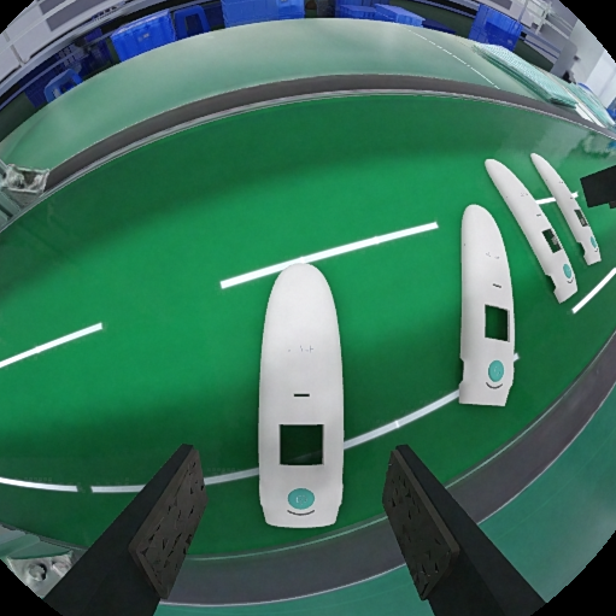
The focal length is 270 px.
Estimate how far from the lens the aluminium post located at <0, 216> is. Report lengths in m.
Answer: About 0.138 m.
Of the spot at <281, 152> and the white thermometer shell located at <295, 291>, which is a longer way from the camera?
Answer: The spot at <281, 152>, by depth.
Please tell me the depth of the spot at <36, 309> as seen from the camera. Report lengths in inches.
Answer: Around 5.2 in.
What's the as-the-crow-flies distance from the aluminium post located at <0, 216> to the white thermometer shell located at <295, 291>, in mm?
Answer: 323 mm or so.
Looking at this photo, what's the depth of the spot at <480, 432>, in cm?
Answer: It's about 12.3 cm away.
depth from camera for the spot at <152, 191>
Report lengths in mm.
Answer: Close to 159 mm.
